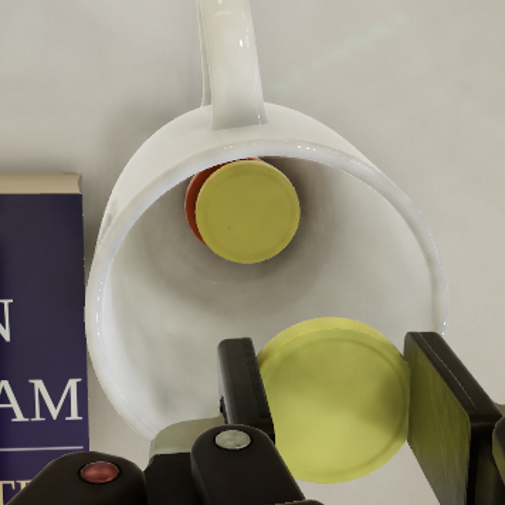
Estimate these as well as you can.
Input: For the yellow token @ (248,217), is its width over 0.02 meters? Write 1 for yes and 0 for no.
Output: 1
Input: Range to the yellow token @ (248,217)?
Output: About 10.8 inches.
